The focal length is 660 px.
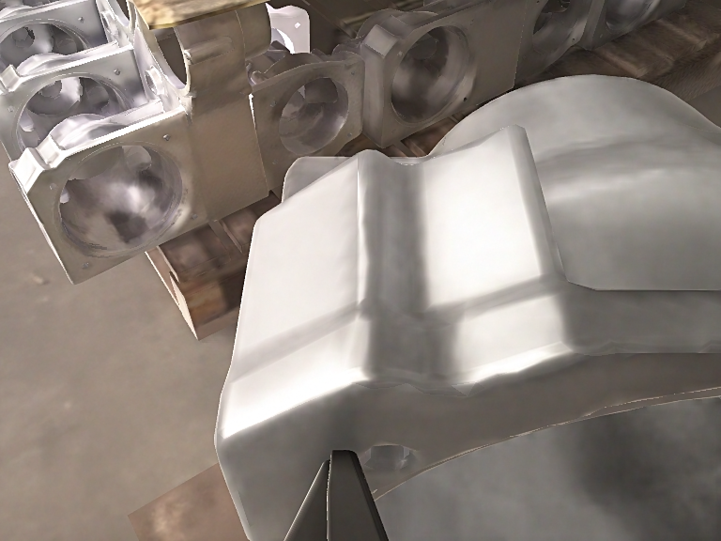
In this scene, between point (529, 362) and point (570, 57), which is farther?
point (570, 57)

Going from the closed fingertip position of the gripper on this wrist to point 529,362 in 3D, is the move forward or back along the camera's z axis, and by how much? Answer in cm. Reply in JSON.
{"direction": "back", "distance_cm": 2.4}

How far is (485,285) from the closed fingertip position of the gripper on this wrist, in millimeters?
41

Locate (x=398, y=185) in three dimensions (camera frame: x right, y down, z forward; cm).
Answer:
(0.7, -1.6, 12.2)

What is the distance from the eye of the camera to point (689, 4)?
1.332 metres

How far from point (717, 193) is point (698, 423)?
13.2 centimetres

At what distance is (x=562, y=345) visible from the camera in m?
0.086

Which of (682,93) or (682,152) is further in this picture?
(682,93)

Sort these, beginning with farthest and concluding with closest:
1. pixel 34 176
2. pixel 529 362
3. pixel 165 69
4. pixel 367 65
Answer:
pixel 367 65 → pixel 165 69 → pixel 34 176 → pixel 529 362

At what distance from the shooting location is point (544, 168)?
0.500ft

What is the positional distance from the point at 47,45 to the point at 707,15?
1.224 m

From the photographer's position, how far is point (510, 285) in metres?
0.098

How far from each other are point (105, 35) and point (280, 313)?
101.8 centimetres

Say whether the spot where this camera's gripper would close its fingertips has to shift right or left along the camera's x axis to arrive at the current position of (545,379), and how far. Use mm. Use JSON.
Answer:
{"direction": "right", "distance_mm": 28}

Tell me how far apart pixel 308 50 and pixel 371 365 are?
100.6 centimetres

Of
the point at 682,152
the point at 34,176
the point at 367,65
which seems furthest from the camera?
the point at 367,65

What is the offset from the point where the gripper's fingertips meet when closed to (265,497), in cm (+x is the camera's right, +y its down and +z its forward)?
(-1.3, 0.5, 0.3)

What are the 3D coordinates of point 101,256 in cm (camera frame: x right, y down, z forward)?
(-32.3, -1.7, 82.2)

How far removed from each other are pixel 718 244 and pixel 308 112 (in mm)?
901

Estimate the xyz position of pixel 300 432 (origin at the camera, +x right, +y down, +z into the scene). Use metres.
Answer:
(-0.009, 0.024, 0.099)

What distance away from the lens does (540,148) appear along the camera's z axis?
6.54 inches

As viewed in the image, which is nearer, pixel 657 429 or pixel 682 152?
pixel 682 152

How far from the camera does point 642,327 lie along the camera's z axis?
0.087 meters

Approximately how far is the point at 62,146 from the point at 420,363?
0.760m

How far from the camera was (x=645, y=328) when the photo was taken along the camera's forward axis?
3.41 inches

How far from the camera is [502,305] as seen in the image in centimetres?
9.5

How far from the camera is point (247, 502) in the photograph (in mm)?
117
